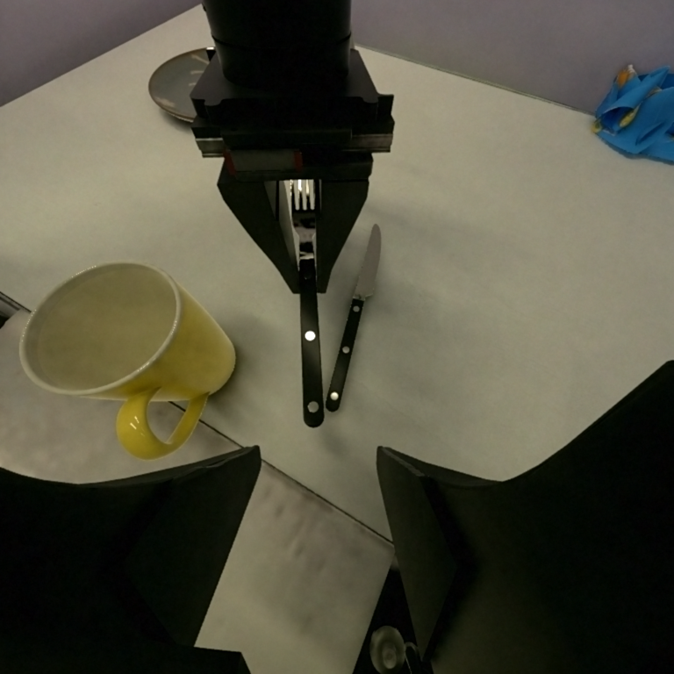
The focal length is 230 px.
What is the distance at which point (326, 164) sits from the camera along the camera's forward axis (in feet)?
0.315

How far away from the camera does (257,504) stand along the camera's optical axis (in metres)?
0.176

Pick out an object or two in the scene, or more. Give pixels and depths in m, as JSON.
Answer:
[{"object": "fork", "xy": [310, 375], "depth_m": 0.145}, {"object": "knife", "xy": [351, 330], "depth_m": 0.228}, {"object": "yellow mug", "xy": [180, 352], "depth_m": 0.131}]

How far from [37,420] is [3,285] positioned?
6.71 inches

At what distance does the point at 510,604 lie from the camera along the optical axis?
0.113ft

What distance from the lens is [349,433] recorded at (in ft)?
0.656

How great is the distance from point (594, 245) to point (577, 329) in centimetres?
13.4

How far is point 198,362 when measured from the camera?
0.495 ft

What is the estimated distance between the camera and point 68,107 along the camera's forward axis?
0.355m

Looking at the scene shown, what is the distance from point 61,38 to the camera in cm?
40.1

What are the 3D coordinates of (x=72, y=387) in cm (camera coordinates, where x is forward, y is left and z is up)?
(12.2, 14.3, -2.7)

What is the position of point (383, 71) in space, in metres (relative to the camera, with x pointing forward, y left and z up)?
(0.421, -0.088, 0.496)

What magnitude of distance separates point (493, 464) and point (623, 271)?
0.962 ft

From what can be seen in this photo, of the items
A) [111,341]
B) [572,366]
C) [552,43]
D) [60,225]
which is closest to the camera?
[111,341]

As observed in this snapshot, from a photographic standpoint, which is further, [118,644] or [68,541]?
[68,541]

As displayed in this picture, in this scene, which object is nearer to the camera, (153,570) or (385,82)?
(153,570)

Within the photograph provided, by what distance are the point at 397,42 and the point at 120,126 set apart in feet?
1.883

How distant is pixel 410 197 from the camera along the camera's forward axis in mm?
306
